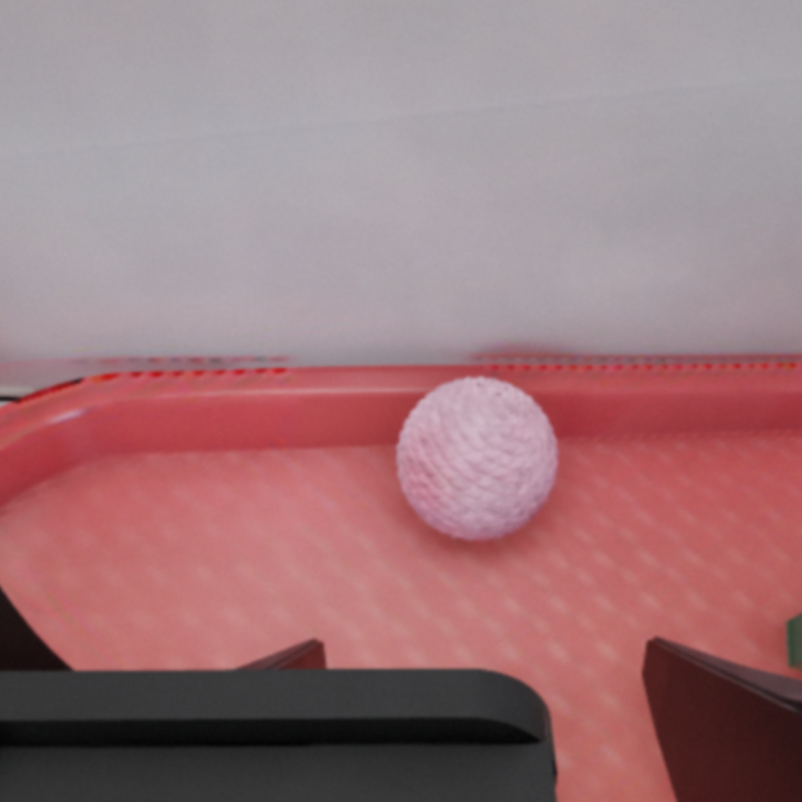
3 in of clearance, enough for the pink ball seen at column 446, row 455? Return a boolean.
true
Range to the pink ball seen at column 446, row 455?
0.165 m
